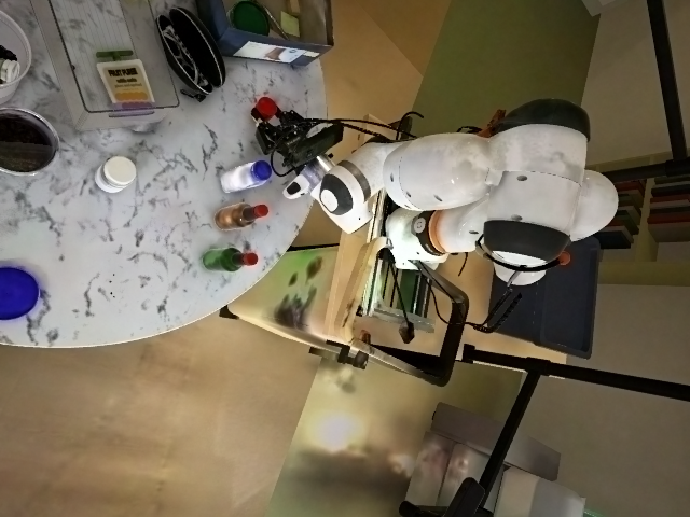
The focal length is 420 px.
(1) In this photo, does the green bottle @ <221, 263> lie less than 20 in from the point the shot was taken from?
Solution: no
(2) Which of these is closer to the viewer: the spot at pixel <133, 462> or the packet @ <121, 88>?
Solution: It looks like the packet @ <121, 88> is nearer.
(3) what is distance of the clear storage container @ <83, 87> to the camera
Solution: Looks like 29.9 in.
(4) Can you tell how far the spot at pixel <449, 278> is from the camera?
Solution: About 51.5 in.
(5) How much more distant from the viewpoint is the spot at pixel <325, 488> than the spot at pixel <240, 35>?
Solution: That's about 44.4 in.
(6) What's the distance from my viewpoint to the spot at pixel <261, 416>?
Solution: That's 69.9 in.
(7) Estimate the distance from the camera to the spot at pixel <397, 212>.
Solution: Close to 43.3 in.
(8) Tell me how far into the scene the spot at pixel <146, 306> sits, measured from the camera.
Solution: Its depth is about 32.5 in.
